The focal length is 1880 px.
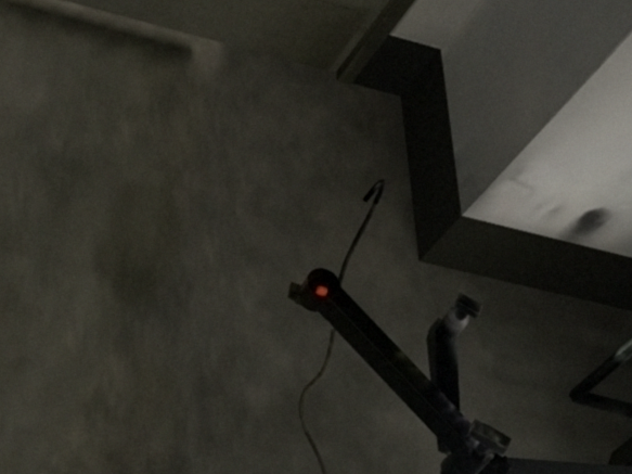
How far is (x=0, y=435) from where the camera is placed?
9.733 feet

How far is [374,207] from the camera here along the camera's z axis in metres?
1.61

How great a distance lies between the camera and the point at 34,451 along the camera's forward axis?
2977mm

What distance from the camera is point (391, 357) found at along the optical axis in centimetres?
165.6

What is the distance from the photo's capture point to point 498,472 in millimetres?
1678
